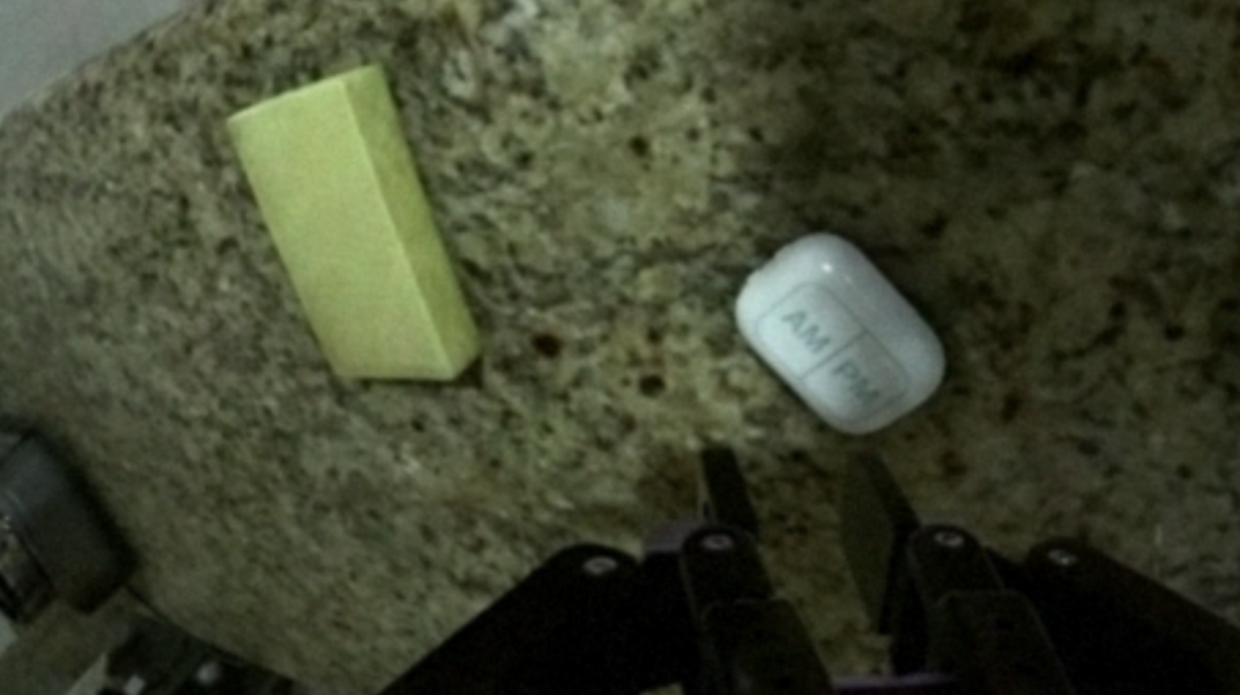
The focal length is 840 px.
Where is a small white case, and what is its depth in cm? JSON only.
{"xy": [890, 368], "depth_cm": 22.2}
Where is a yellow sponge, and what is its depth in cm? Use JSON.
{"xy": [376, 233], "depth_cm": 26.6}
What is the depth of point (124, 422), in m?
0.496
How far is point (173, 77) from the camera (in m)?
0.284
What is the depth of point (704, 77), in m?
0.212
